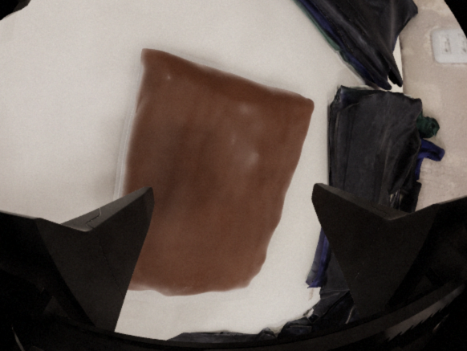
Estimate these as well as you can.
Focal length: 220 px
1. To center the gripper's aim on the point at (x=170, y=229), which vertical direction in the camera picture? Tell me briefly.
Should be down.
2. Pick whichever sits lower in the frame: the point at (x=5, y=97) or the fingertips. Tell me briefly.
The fingertips are lower in the frame.
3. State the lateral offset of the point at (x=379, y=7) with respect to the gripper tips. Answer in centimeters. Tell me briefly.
Should be 26 cm to the right.
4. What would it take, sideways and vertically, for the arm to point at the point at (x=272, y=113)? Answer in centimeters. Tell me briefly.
That's 5 cm to the right and 3 cm up.
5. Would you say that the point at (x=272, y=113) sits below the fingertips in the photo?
No.
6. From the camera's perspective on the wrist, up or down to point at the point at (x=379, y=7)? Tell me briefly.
Up from the camera's view.
